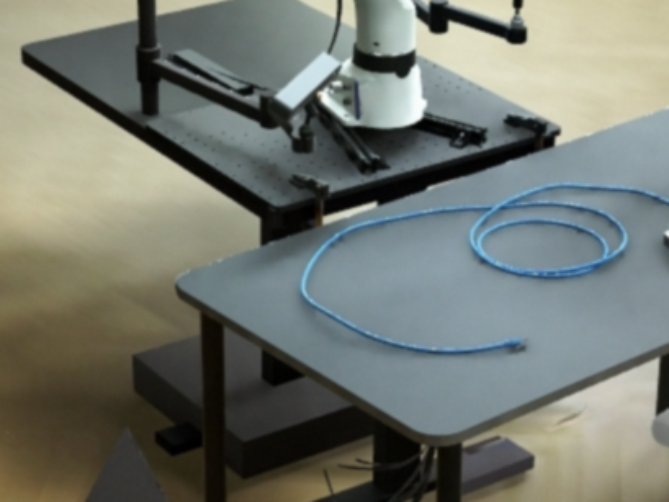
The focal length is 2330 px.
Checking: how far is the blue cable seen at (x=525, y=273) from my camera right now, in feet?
approximately 12.8 feet

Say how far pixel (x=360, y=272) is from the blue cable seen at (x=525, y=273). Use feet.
approximately 0.9 feet

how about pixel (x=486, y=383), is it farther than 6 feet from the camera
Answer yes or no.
yes

